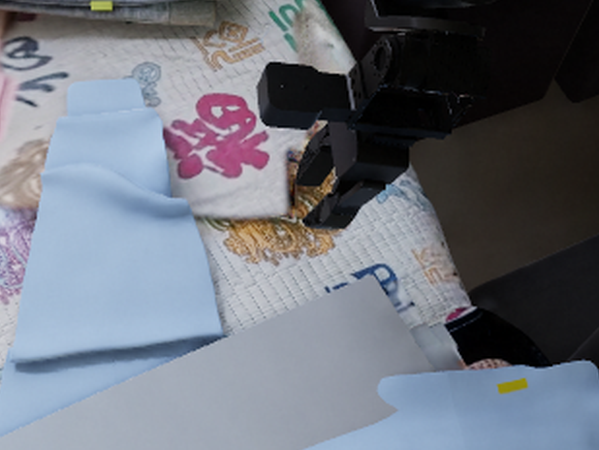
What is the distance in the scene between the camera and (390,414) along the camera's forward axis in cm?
100.6

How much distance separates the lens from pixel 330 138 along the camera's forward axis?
91.4cm

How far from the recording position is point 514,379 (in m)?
1.033

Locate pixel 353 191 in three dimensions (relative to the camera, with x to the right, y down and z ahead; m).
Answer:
(0.049, -0.031, 0.896)

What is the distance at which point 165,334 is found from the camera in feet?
3.342

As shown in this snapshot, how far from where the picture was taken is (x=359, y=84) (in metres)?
0.814

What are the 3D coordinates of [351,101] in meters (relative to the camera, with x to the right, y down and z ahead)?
(0.044, -0.103, 0.822)

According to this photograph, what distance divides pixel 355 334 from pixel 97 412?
10.50 inches

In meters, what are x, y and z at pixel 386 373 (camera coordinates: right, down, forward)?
(0.089, 0.150, 1.023)

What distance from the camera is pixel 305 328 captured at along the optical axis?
3.397 ft

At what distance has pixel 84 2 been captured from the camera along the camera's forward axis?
117.3 cm

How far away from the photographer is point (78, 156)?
3.663 feet

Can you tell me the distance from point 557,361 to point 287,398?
42.5cm

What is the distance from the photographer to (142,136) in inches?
44.41
